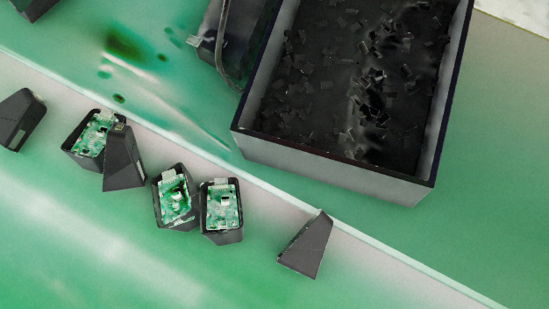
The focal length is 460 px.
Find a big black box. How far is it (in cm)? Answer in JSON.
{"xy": [343, 38], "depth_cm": 47.0}
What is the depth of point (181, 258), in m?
0.468
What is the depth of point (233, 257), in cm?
46.7
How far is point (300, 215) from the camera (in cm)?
47.7
